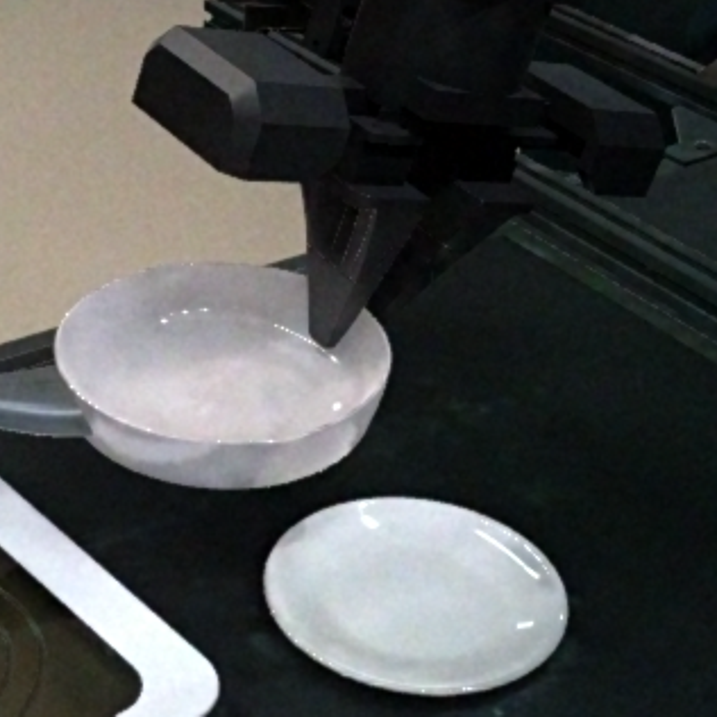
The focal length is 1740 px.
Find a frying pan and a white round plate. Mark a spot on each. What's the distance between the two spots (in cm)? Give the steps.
Frying pan: at (162, 350), depth ≈ 60.7 cm
White round plate: at (482, 631), depth ≈ 57.2 cm
Offset in the image plane ≈ 13.8 cm
Depth offset = 60.7 - 57.2 = 3.5 cm
Distance = sqrt(offset in the image plane^2 + depth offset^2) = sqrt(13.8^2 + 3.5^2) = 14.2 cm
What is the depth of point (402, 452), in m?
0.664
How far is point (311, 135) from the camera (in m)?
0.507
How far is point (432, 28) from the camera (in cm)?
53.0
